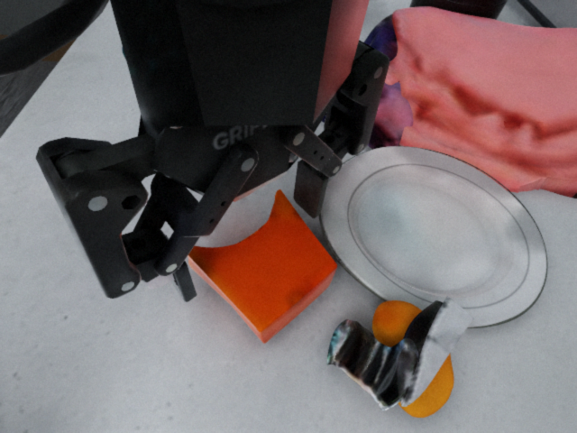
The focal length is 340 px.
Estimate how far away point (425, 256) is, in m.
0.244
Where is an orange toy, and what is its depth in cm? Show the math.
Pixel: (402, 365)
Endpoints: (379, 405), (410, 303)
Size in pixels = √((410 - 379)² + (405 - 303)²) = 107 px
Real size ≈ 5.3 cm
Depth = focal length × real size / size in pixels = 340 × 5.3 / 107 = 16.8 cm
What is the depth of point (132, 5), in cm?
7.7
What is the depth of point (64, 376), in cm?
18.5
